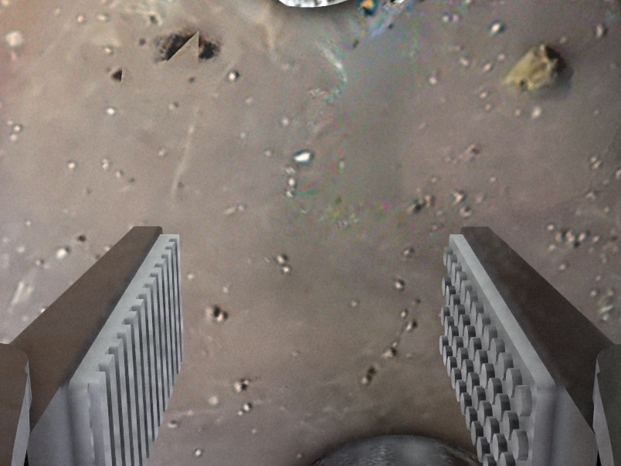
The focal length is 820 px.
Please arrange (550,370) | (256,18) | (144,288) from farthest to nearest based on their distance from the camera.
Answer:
(256,18)
(144,288)
(550,370)

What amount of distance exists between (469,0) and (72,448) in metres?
0.178

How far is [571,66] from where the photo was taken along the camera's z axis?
0.749 ft

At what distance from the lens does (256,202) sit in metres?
0.243

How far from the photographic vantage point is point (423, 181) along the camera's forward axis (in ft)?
0.783

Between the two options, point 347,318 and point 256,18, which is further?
point 347,318

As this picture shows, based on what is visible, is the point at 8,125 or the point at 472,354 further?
the point at 8,125

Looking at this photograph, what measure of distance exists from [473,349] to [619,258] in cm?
15.2

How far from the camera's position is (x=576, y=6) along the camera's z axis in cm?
22.4

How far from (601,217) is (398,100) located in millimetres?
69

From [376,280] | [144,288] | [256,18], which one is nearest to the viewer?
[144,288]

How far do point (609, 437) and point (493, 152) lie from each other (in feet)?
0.592

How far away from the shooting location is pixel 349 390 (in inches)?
10.12

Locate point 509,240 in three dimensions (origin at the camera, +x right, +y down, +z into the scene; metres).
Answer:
(0.059, 0.002, 0.242)

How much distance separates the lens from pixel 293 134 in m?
0.236

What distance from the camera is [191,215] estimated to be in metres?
0.244

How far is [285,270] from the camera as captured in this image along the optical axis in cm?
24.8

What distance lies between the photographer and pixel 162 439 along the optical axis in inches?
10.44

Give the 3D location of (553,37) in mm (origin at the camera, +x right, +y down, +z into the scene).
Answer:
(67, -54, 226)

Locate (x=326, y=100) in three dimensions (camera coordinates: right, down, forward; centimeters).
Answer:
(0.5, -3.8, 23.3)

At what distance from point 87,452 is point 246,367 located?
0.569 feet

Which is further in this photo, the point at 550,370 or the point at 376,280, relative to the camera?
the point at 376,280

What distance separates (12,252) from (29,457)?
0.628 feet
